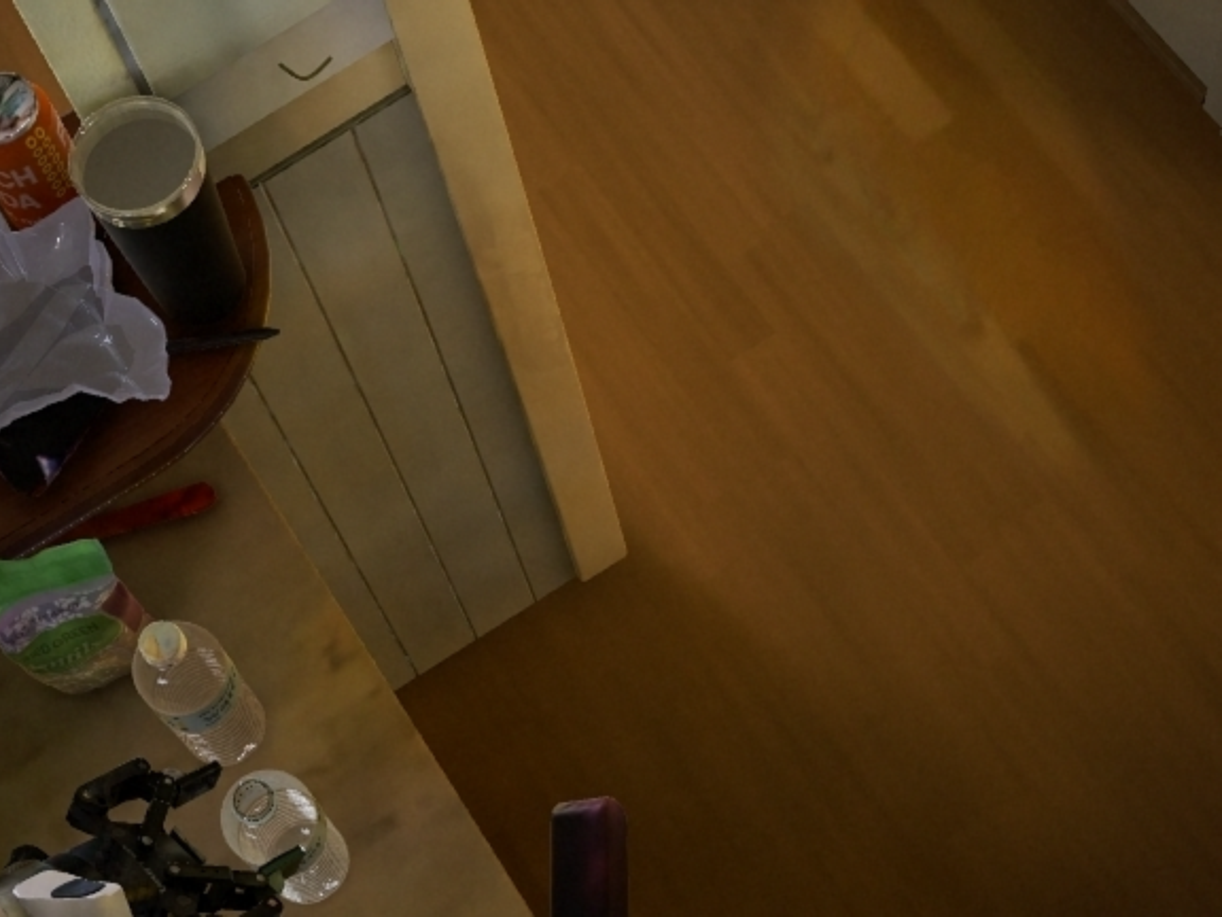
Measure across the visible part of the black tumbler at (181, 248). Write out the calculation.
Real span ≈ 7.0 cm
Edges: (135, 271), (229, 226)
Apparent span = √((229 - 135)² + (271 - 226)²) = 104 px
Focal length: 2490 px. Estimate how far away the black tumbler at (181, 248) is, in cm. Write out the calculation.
Distance = focal length · real span / apparent span = 2490 · 7.0 / 104 = 167.6 cm
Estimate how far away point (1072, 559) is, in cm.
264.3
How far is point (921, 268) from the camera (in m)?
2.806
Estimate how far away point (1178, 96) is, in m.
2.832
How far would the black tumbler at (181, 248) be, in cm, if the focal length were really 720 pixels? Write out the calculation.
Distance = focal length · real span / apparent span = 720 · 7.0 / 104 = 48.5 cm
